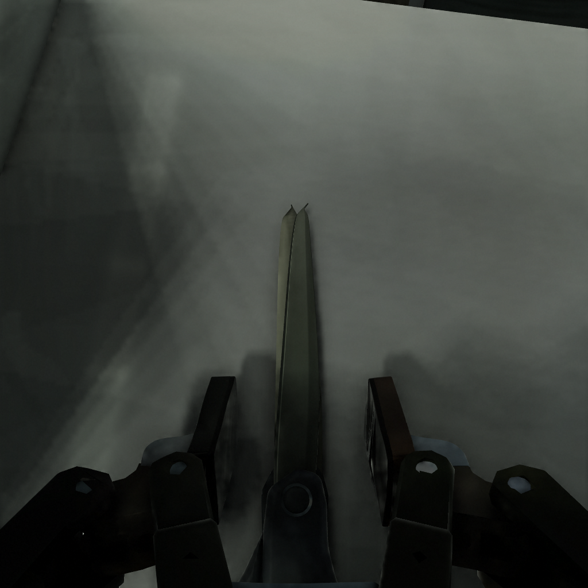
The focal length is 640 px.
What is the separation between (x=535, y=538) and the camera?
124 millimetres

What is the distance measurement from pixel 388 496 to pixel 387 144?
0.127m

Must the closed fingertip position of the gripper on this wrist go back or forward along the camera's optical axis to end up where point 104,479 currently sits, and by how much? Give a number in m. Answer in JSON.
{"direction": "back", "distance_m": 0.050}

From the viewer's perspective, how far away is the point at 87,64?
237mm

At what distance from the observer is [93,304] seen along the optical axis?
207mm

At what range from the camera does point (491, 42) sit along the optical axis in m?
0.241

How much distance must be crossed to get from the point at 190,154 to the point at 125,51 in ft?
0.169

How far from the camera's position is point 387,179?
0.222 meters

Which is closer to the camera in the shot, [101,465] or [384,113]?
[101,465]

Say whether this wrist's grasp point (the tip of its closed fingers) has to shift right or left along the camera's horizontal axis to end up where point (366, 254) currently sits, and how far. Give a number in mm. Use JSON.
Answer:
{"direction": "right", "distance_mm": 22}

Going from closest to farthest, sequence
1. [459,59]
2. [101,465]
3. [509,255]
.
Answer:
1. [101,465]
2. [509,255]
3. [459,59]

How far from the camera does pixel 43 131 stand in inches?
8.95

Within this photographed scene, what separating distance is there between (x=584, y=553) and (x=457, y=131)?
0.506 ft

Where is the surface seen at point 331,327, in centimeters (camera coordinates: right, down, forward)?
(1.2, 1.1, 20.5)

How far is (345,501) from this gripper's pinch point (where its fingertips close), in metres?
0.033

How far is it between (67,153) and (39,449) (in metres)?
0.102

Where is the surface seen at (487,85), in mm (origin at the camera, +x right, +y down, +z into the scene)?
(71, -77, 235)

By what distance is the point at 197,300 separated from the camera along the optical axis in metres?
0.207

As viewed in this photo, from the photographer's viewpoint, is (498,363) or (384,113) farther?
(384,113)

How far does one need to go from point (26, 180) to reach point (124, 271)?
0.165ft

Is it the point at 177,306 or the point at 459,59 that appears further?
the point at 459,59

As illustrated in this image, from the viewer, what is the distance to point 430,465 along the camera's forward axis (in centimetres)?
13.9

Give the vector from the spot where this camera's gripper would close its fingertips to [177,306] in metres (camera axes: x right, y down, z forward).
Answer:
(-0.040, -0.028, 0.021)

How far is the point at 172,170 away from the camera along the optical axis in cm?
22.3

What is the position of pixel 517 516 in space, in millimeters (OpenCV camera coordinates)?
(45, 45, 127)

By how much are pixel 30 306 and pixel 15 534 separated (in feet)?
0.330

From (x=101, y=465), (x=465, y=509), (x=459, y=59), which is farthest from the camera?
(x=459, y=59)
